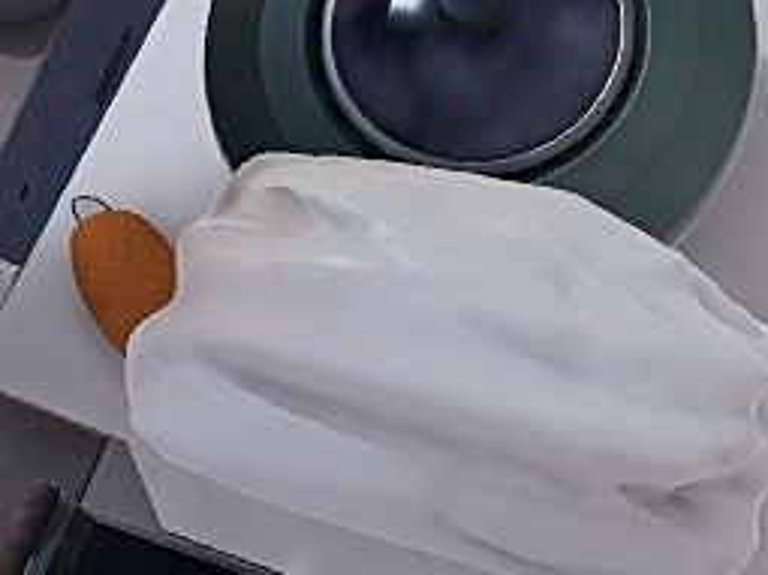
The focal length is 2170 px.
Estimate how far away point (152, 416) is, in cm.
93.0
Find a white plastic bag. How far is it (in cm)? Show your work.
Location: (658, 392)
Edges: (177, 242), (763, 499)
Size in pixels = √((763 - 177)² + (499 - 242)²) = 640 px
True size ≈ 27.4 cm
Distance from the camera = focal length × true size / size in pixels = 2170 × 27.4 / 640 = 92.9 cm
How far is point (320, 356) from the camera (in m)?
0.887
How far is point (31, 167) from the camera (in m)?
1.820
